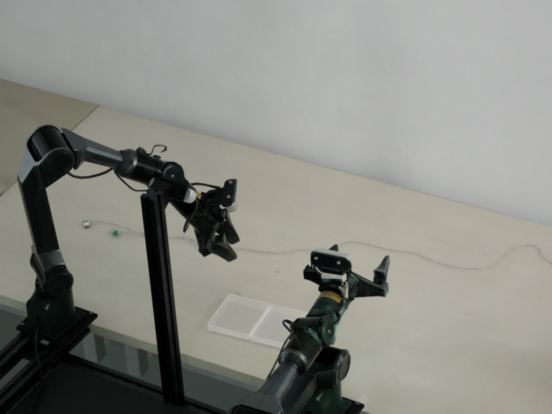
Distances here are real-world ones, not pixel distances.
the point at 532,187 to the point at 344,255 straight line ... 0.71 metres.
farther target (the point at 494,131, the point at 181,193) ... The point at 494,131.
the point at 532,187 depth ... 4.21 metres.
